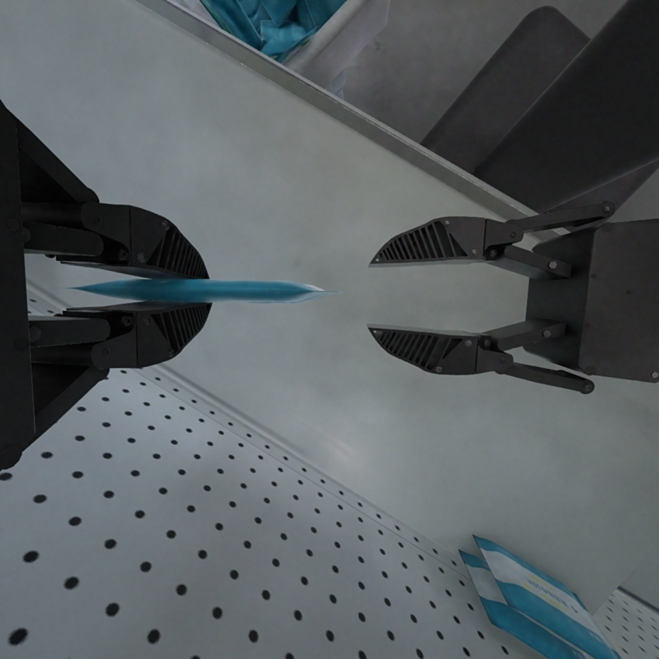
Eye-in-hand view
<question>Depth-wise, the surface at (498, 59) or the wipe packet at (547, 610): which comes first?
[a] the wipe packet at (547, 610) [b] the surface at (498, 59)</question>
<answer>a</answer>
<question>Judge whether the surface at (455, 260) lies more than 30 cm away from the camera.
[a] No [b] Yes</question>
<answer>a</answer>
<question>distance camera the surface at (564, 266)
[a] 16 cm [b] 36 cm</question>
<answer>a</answer>
<question>the depth at the surface at (575, 624)?
[a] 39 cm [b] 20 cm [c] 28 cm [d] 14 cm</question>
<answer>c</answer>
<question>does the camera sit more than 4 cm from the surface at (12, 438)
[a] No [b] Yes</question>
<answer>b</answer>
<question>How far does the surface at (600, 292) lie from the point of view of this shot?
[a] 8 cm [b] 15 cm [c] 4 cm [d] 2 cm</question>
<answer>b</answer>
